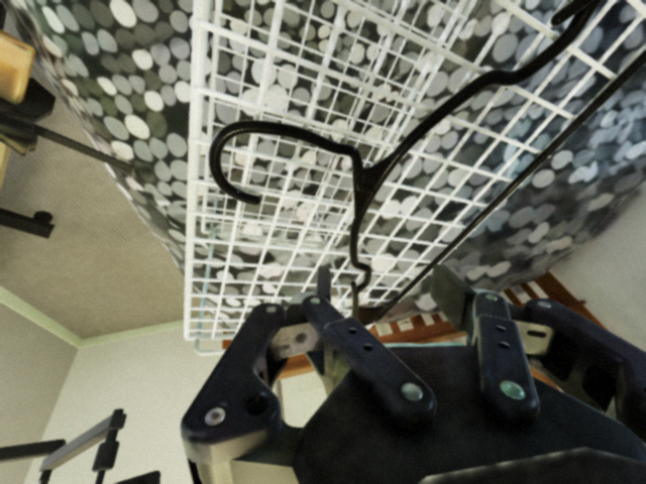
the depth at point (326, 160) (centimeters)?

That's 61.2 cm.

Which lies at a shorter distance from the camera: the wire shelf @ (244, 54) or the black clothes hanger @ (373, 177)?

The black clothes hanger is the nearer one.

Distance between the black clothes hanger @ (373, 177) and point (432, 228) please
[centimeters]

Somewhere around 72.9 cm.

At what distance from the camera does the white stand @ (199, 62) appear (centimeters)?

Somewhere near 12.5 cm.

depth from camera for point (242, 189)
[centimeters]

I'd say 17.9 cm.

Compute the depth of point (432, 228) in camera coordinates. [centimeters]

Roughly 84.9 cm from the viewpoint.

